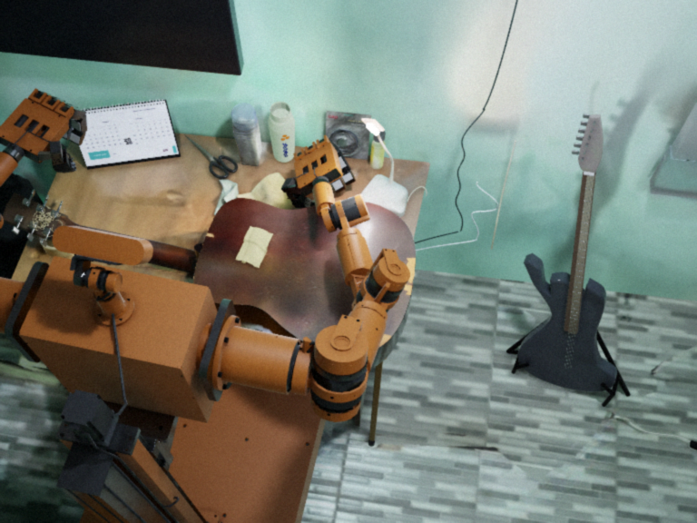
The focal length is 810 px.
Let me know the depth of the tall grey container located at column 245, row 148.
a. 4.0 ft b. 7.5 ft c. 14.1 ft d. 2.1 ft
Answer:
b. 7.5 ft
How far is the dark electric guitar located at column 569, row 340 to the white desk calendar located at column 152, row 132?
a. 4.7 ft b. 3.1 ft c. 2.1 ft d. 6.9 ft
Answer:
a. 4.7 ft
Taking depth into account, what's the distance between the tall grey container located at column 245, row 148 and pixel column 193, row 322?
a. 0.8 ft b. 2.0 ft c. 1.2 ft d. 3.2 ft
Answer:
d. 3.2 ft
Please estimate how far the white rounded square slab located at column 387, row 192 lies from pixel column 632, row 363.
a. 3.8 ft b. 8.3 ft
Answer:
a. 3.8 ft
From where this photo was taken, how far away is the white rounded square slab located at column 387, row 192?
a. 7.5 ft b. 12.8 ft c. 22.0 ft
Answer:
a. 7.5 ft
